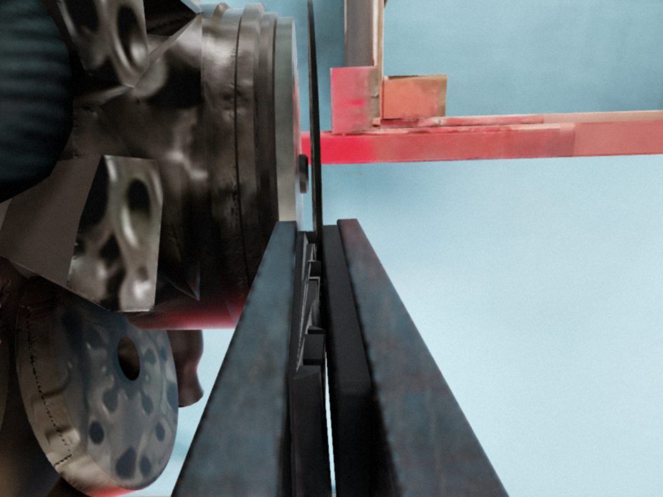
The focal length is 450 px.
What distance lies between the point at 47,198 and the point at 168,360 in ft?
0.459

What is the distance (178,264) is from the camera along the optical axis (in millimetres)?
124

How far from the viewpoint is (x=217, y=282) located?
0.136 metres

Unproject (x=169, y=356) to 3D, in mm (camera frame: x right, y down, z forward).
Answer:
(-86, 57, 235)

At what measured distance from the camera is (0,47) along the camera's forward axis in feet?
0.266

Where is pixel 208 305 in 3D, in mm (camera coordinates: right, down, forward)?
(-40, 18, 144)

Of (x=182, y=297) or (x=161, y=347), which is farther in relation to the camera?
(x=161, y=347)

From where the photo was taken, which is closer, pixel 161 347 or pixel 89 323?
pixel 89 323

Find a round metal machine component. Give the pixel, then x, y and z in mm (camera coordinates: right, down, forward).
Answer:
(288, 187), at (-12, -17, 127)

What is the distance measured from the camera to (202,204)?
12.3 centimetres

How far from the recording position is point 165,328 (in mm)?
164

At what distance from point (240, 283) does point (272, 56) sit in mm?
69

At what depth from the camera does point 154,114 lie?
0.374 feet

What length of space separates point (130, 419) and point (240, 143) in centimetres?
12.5

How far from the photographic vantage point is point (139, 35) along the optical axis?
0.375 feet

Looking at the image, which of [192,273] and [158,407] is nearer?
[192,273]

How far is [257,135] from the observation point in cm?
12.3
